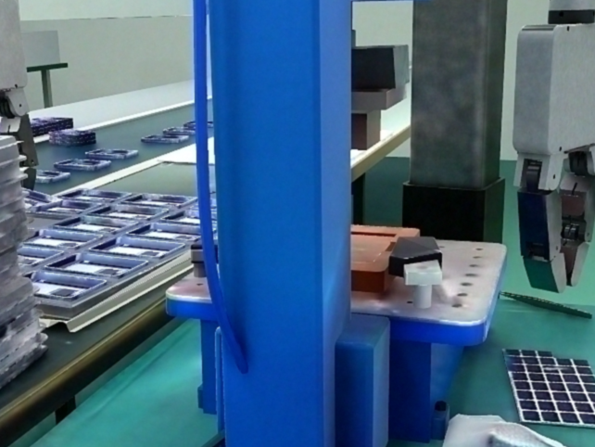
From the camera's viewpoint, the farther of pixel [265, 298] and the block at [425, 264] is the block at [425, 264].
Pixel [63, 244] sits 109.6 cm from the camera.
In this image, the depth of the white rag at [504, 441] is roughly 65.3 cm.
The estimated depth of pixel [158, 130] from the camera is 234.4 cm.
The real-world distance between the white rag at [504, 441] and the block at [425, 264] is approximately 14.9 cm.
